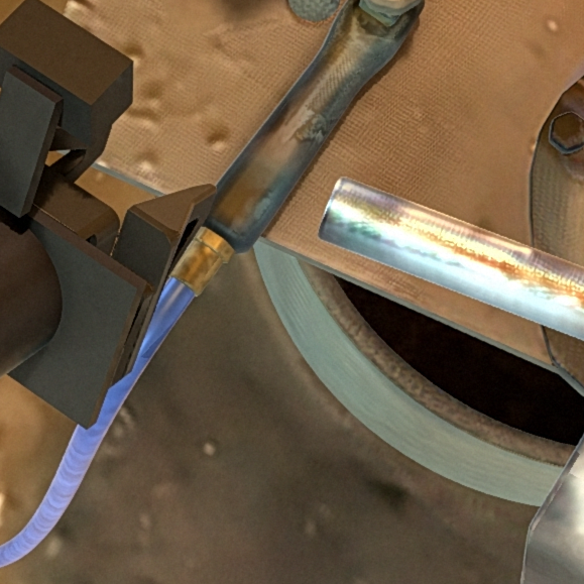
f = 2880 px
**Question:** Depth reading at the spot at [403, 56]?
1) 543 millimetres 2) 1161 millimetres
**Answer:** 2

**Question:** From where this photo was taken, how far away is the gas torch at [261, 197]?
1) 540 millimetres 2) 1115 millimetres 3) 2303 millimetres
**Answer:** 2

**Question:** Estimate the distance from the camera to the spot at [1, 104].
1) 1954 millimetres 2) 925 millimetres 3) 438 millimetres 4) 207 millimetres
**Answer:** 2

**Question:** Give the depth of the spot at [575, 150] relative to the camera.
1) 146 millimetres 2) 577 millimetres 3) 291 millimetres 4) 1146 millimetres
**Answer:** 4

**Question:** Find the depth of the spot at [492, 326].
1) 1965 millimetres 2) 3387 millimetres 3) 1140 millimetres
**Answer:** 3

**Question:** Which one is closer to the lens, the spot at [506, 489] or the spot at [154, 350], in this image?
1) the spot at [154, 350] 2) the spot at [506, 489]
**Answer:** 1

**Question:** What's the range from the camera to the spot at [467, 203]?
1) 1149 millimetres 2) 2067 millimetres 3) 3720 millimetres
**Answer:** 1

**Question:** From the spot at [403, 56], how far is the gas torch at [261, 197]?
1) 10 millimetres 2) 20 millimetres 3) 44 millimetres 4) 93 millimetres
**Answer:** 4

